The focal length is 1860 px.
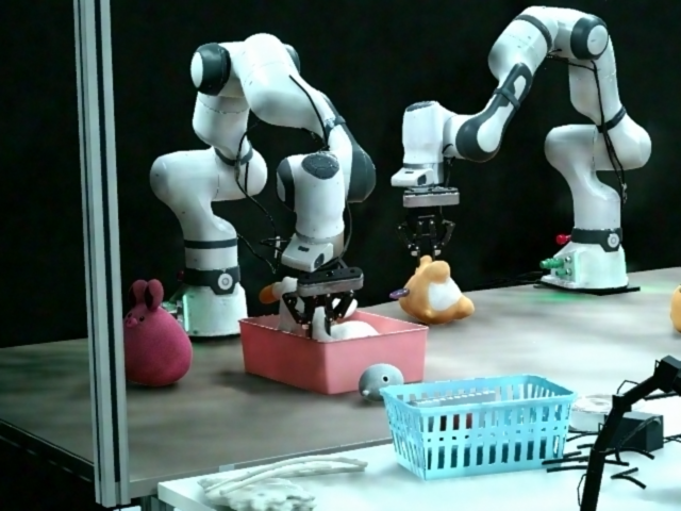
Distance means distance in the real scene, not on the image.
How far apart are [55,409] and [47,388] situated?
0.198m

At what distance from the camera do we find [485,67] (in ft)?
14.931

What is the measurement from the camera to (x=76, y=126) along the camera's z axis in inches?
157.46

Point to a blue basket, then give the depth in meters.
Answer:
[529,406], 2.813 meters

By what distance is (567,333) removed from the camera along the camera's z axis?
156.55 inches

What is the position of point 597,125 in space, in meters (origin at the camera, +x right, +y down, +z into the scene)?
(0.609, -0.309, 4.422)

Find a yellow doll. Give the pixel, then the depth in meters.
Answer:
(432, 299), 4.053 meters

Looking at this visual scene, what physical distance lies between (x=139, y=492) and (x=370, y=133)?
1746 mm

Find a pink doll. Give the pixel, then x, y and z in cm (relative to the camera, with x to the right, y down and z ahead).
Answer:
[168,348], at (-31.9, 17.3, 345.8)

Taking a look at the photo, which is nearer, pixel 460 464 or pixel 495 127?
pixel 460 464

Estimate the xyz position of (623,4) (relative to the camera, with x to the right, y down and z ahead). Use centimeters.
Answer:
(72.2, -64.1, 476.7)

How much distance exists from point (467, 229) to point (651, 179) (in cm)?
59.5

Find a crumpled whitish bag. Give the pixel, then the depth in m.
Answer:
(239, 495), 2.655 m

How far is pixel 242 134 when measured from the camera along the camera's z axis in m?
3.867

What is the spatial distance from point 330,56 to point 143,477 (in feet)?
5.611

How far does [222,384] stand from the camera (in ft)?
11.522

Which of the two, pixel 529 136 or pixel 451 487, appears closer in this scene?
pixel 451 487

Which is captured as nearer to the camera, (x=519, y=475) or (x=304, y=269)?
(x=519, y=475)

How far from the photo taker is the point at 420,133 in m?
4.078

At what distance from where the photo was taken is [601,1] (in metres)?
4.730

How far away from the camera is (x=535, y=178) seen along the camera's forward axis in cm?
466.1
